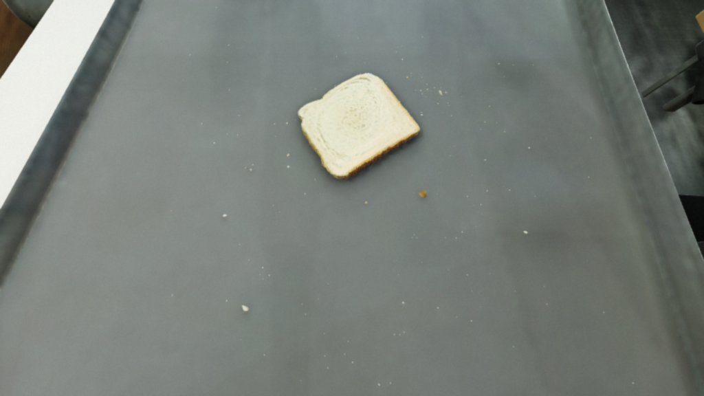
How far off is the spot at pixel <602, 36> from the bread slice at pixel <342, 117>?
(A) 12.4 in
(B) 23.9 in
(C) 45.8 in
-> (A)
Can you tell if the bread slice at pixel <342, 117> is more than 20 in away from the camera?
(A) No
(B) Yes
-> (A)
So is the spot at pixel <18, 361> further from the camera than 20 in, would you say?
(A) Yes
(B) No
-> (B)
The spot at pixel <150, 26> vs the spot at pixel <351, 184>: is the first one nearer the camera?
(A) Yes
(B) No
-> (B)
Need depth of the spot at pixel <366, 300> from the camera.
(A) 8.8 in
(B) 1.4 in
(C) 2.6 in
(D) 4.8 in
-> (A)
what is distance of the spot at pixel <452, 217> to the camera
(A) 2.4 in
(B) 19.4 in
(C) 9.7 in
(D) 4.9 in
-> (C)
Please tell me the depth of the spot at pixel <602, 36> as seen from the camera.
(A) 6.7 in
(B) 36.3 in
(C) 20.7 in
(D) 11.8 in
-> (D)
